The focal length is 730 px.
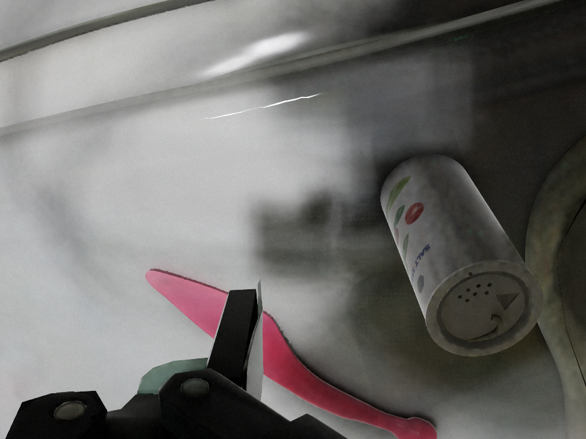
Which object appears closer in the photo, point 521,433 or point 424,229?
point 424,229

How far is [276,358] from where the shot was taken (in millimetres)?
367

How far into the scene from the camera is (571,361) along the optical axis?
37.1 cm

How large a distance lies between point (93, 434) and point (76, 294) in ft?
0.860

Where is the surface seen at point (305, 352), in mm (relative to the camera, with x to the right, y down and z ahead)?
(7, 69, 377)

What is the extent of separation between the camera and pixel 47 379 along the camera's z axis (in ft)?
1.253

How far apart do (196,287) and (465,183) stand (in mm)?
136

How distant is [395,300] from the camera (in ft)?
1.187

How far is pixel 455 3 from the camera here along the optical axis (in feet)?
1.020

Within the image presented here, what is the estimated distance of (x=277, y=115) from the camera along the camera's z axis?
31.1cm

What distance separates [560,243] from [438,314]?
10.2 centimetres

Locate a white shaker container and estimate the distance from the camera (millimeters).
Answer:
(459, 219), 272 millimeters

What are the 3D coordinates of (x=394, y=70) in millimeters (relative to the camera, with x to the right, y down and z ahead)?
(42, -62, 304)

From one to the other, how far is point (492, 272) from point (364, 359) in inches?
5.65

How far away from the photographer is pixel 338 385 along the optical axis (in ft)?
1.278

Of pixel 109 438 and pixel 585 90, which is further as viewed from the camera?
pixel 585 90

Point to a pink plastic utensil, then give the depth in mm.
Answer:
(426, 434), 389 mm

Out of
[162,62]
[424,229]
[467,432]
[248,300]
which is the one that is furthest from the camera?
[467,432]

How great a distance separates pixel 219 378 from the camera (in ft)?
0.378
